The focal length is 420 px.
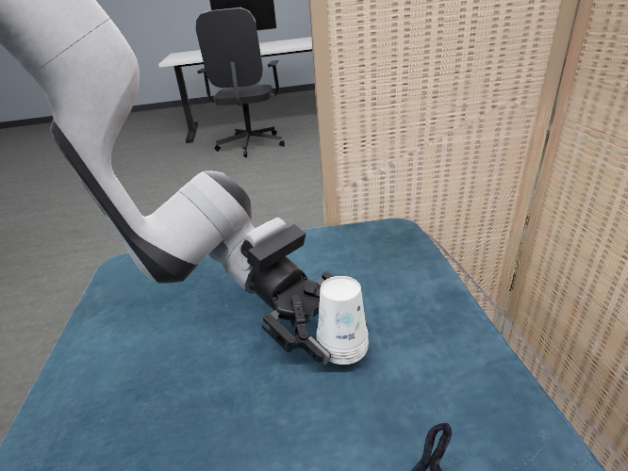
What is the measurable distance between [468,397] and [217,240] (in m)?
0.39

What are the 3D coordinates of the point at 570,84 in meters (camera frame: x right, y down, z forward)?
(0.507, -0.299, 0.863)

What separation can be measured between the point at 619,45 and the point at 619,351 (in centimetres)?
56.0

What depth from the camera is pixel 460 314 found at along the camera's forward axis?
672 millimetres

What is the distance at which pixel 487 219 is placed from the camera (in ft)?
3.40

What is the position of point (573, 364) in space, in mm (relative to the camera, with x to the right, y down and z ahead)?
(577, 286, 961)

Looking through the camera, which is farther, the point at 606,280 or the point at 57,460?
the point at 606,280

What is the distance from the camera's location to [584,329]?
0.92m

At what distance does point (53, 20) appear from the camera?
1.364ft

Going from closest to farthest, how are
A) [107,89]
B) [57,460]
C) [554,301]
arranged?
[107,89] → [57,460] → [554,301]

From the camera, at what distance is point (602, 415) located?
0.90 meters

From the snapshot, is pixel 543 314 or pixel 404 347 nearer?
pixel 404 347

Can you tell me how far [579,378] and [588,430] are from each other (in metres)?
0.12

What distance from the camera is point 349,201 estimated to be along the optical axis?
3.213 feet

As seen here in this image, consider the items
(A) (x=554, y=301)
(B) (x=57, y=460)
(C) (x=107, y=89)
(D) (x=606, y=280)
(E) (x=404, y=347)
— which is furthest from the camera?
(A) (x=554, y=301)

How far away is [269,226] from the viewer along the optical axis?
60.4cm

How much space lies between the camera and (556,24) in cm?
83.7

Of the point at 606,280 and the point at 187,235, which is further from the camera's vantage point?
the point at 606,280

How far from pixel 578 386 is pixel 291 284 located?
0.75 m

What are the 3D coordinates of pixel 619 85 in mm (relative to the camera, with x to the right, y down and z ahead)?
(531, -262, 763)

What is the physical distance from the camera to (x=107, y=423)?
538mm

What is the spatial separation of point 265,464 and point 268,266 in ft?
0.81

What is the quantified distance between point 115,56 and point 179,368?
1.387ft
